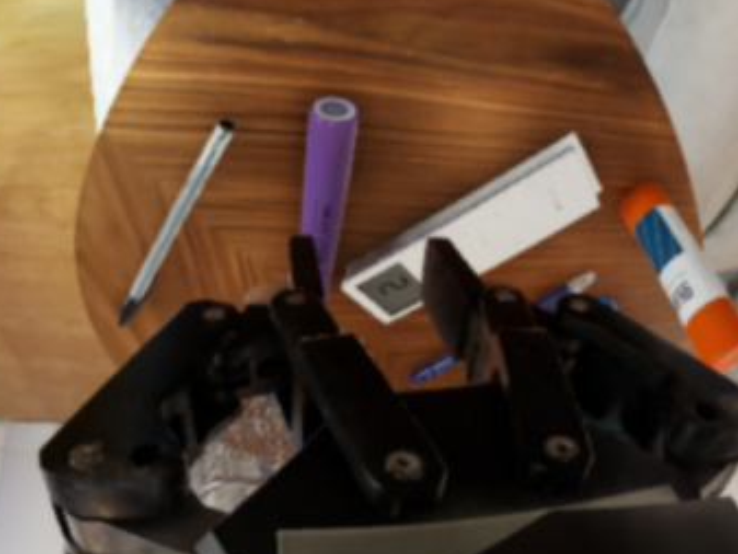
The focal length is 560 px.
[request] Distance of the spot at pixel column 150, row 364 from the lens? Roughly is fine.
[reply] 10 cm
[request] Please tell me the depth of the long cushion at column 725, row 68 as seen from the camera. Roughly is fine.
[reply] 57 cm
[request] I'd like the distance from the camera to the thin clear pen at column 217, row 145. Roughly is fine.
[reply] 21 cm
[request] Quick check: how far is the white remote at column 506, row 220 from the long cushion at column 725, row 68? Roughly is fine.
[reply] 55 cm
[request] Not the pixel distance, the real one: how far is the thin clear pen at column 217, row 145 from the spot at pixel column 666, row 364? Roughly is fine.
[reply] 18 cm
